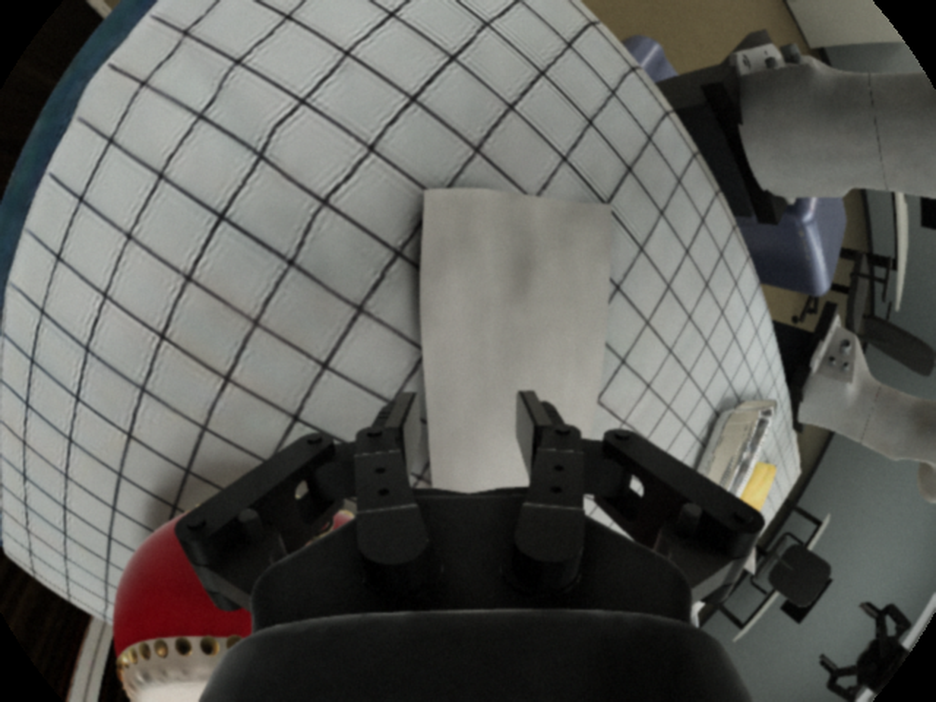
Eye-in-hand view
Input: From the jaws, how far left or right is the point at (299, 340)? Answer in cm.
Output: 9.3 centimetres to the left
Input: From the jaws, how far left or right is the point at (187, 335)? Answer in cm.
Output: 15.6 centimetres to the left
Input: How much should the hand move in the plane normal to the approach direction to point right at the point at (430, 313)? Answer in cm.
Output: 2.0 centimetres to the left, then 3.4 centimetres up
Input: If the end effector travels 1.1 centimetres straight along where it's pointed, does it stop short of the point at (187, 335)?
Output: yes
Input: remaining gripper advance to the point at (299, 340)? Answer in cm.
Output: 4.5 centimetres
